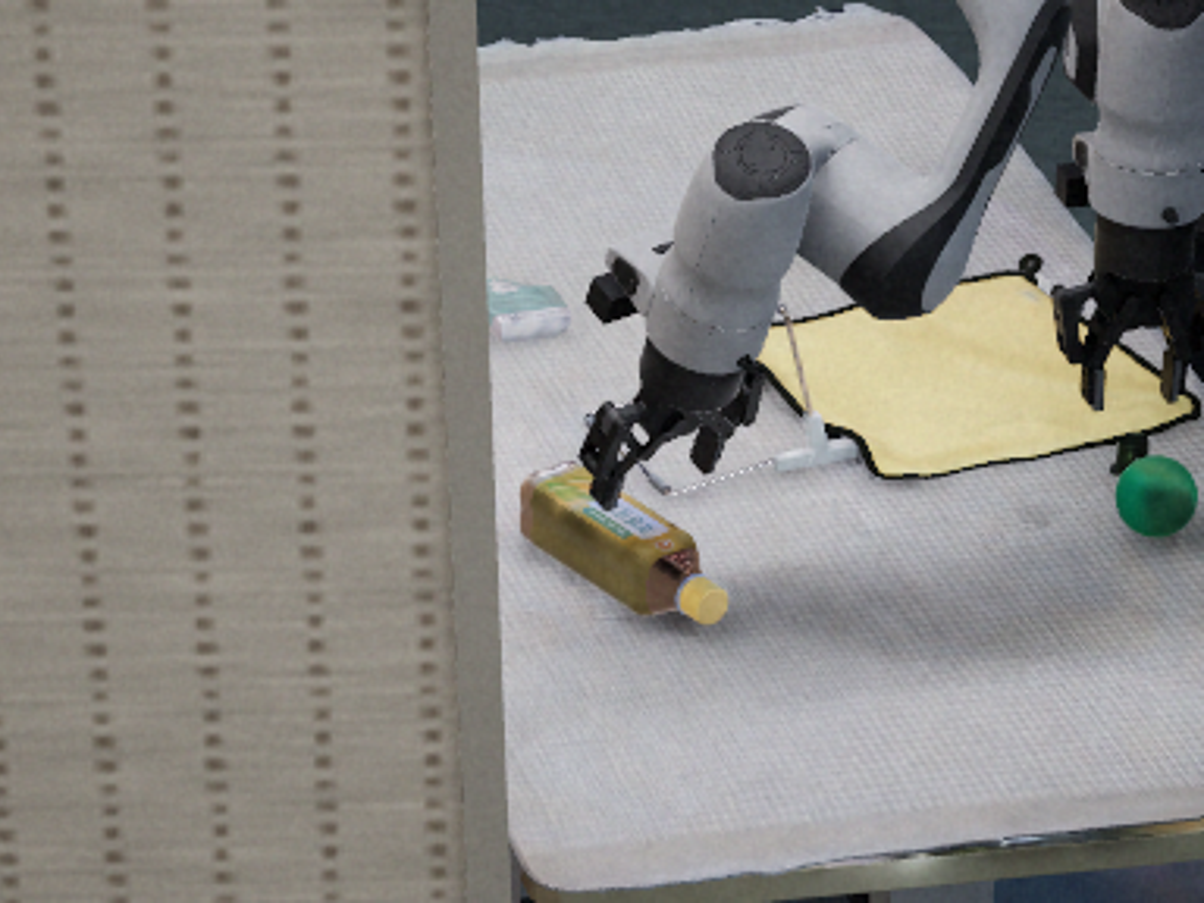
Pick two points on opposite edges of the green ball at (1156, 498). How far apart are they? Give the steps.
Real size ≈ 6.1 cm
Edges: (1156, 455), (1156, 536)
Apparent size = 536 - 455 = 81 px
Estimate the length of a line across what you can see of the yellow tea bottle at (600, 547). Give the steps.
Real size ≈ 6.9 cm
Edges: (582, 576), (634, 498)
Apparent size = √((634 - 582)² + (576 - 498)²) = 94 px
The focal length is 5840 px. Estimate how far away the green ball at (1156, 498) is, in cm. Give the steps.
Depth = focal length × real size / apparent size = 5840 × 6.1 / 81 = 439.8 cm
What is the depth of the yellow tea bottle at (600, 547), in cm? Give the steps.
Depth = focal length × real size / apparent size = 5840 × 6.9 / 94 = 428.7 cm
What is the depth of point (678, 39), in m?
5.227
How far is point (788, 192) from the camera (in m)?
4.042
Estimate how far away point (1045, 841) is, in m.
4.025
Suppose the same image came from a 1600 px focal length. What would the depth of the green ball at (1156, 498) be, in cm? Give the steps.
Depth = focal length × real size / apparent size = 1600 × 6.1 / 81 = 120.5 cm
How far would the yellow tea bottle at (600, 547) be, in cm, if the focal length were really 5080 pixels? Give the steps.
Depth = focal length × real size / apparent size = 5080 × 6.9 / 94 = 372.9 cm
